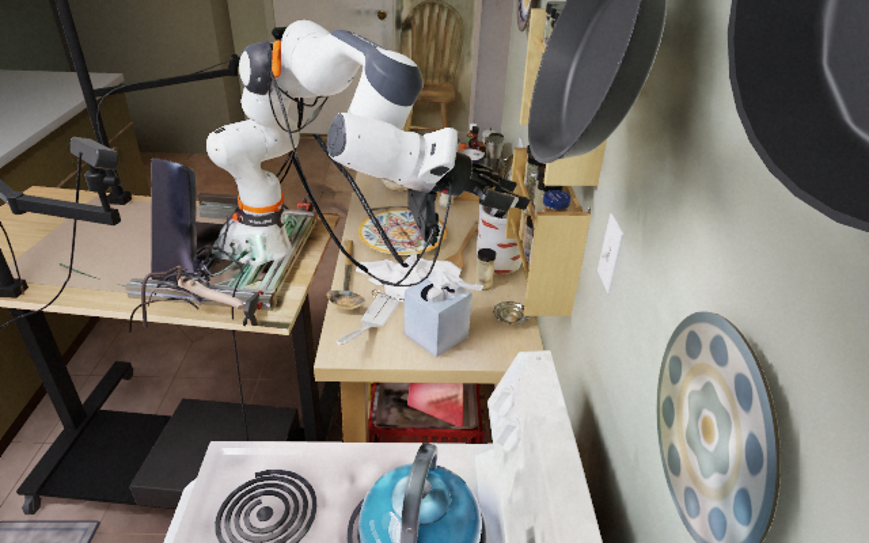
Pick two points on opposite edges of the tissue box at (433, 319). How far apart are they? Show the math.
Physical span ≈ 19.0 cm
Edges: (425, 350), (448, 272)
Span in pixels = √((448 - 425)² + (350 - 272)²) = 81 px
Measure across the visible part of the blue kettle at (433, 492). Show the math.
Physical span ≈ 16.9 cm
Edges: (368, 492), (472, 492)
Span in pixels = 472 - 368 = 104 px
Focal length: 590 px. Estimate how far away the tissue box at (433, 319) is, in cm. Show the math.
Distance from the camera = focal length × physical span / span in pixels = 590 × 19.0 / 81 = 138.4 cm
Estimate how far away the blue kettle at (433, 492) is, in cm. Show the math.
Distance from the camera = focal length × physical span / span in pixels = 590 × 16.9 / 104 = 95.9 cm
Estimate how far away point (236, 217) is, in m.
1.629
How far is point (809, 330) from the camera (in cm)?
46.8
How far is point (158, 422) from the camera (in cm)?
222.8
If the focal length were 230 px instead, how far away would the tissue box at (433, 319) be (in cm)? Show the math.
Distance from the camera = focal length × physical span / span in pixels = 230 × 19.0 / 81 = 54.0 cm
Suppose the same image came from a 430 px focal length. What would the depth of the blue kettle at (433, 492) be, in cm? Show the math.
Distance from the camera = focal length × physical span / span in pixels = 430 × 16.9 / 104 = 69.9 cm
